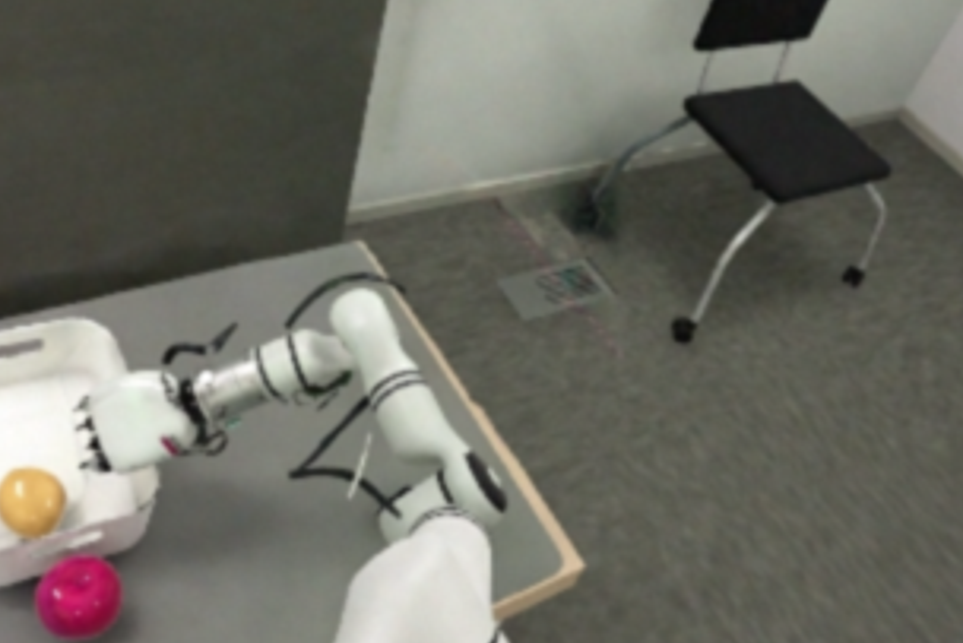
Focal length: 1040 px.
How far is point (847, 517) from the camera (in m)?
2.489
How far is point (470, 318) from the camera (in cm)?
262.4
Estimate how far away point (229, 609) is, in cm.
111.8
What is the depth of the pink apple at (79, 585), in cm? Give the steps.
Real size ≈ 8.1 cm
Edge pixels: (79, 554), (79, 639)
Size in the image = 639 − 554 = 85 px
Depth = focal length × real size / size in the image = 1040 × 8.1 / 85 = 99.1 cm
